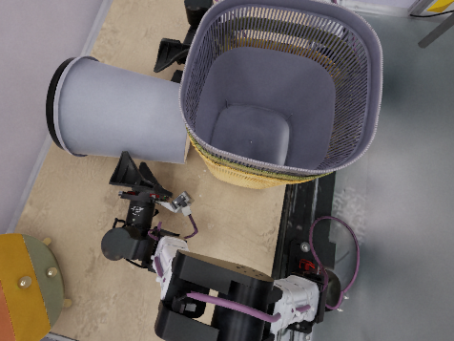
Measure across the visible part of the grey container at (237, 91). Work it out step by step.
True span: about 25.8 cm
Edges: (185, 63), (380, 102)
Span in pixels = sqrt((380 - 185)^2 + (102 - 63)^2) = 199 px
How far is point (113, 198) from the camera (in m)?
0.65
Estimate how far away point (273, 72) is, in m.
0.47
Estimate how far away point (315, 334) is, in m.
0.55
